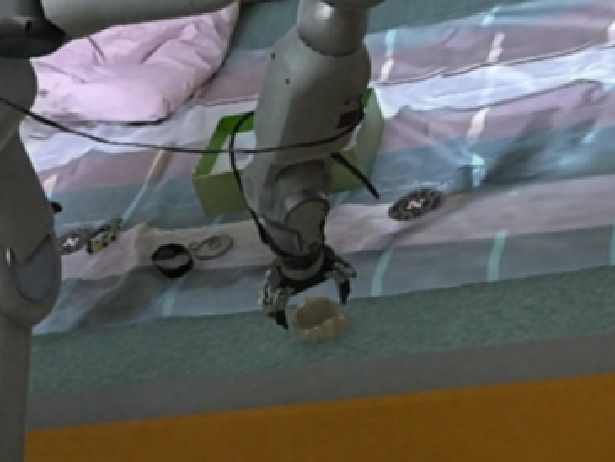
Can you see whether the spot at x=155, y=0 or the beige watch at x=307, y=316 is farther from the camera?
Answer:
The beige watch at x=307, y=316
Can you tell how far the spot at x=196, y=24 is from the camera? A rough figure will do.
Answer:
2.8 m
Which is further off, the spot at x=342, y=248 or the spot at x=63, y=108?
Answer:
The spot at x=63, y=108
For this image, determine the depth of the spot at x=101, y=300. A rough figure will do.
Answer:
2.2 m
